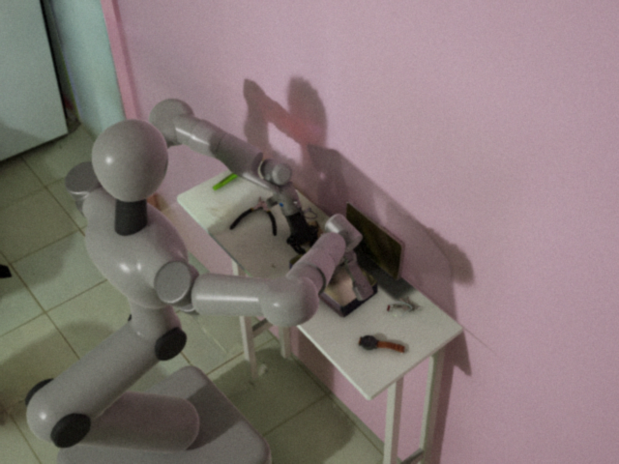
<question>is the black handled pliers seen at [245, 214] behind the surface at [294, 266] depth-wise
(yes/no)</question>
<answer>Yes</answer>
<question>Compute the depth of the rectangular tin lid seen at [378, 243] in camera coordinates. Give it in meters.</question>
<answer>2.52 m</answer>
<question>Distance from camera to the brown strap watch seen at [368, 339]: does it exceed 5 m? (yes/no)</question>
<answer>No</answer>
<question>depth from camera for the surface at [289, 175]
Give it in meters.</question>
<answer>2.37 m</answer>
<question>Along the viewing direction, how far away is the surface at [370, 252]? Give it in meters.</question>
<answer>2.57 m</answer>
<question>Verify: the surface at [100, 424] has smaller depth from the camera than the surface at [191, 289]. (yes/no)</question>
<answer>No</answer>
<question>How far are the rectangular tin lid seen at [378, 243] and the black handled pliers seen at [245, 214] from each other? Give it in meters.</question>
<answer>0.44 m</answer>
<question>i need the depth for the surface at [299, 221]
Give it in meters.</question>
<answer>2.46 m</answer>
